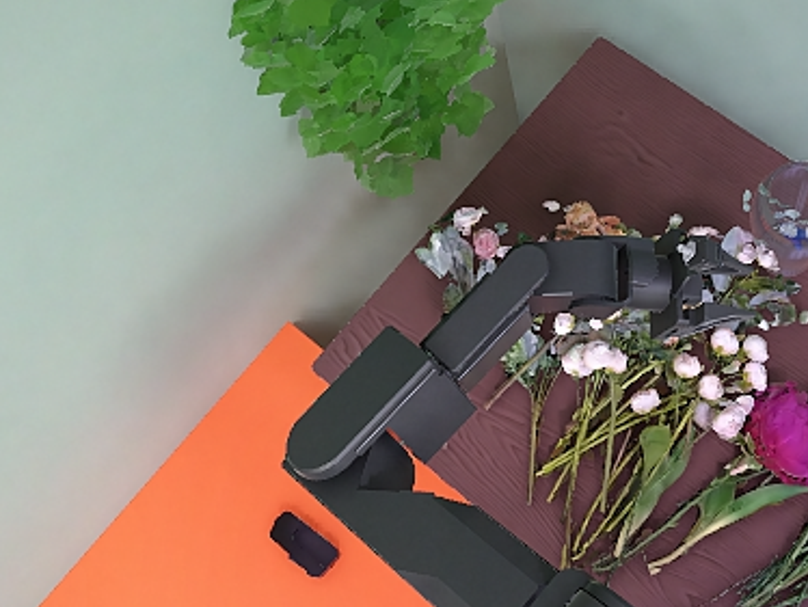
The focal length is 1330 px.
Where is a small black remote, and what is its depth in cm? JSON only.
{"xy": [316, 551], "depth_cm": 201.7}
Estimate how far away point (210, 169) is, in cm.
166.1
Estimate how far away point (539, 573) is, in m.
1.097
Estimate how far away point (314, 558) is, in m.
2.014
